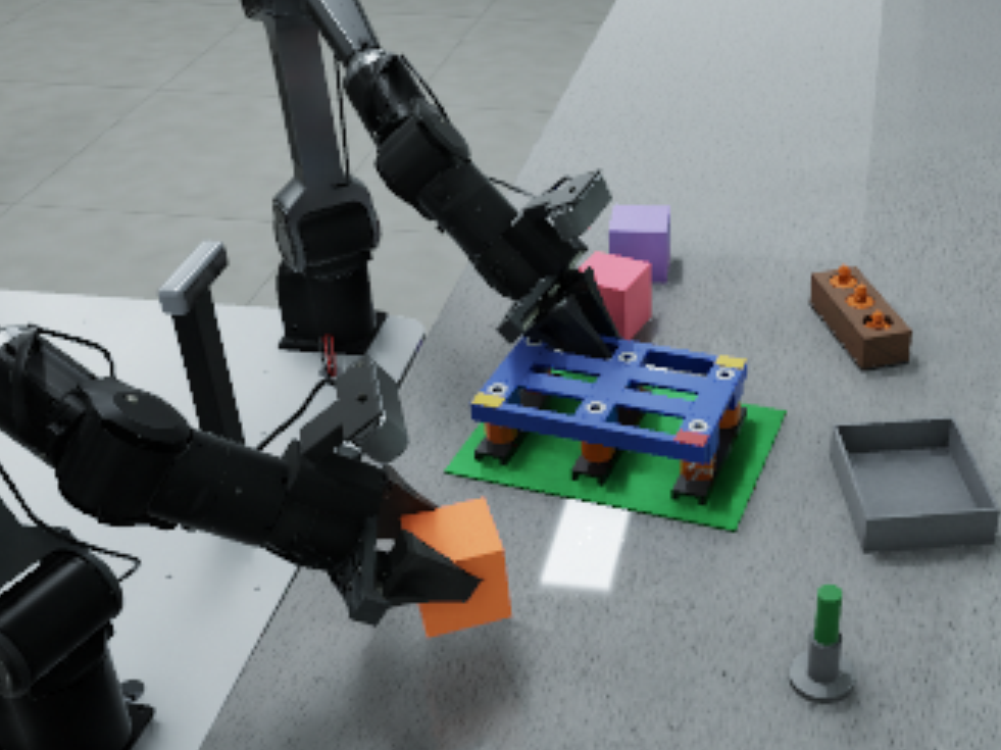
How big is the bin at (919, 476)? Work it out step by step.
Physical span ≈ 11.3 cm
Edge pixels: (842, 489), (985, 478)
Apparent span = sqrt((985 - 842)^2 + (489 - 478)^2) = 143 px
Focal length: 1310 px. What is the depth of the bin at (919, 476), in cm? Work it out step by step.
Distance = focal length * physical span / apparent span = 1310 * 11.3 / 143 = 103.5 cm
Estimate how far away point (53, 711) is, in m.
0.902
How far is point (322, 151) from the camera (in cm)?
131.2
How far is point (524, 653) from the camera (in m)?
0.919
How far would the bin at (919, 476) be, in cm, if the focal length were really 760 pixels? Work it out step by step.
Distance = focal length * physical span / apparent span = 760 * 11.3 / 143 = 60.1 cm
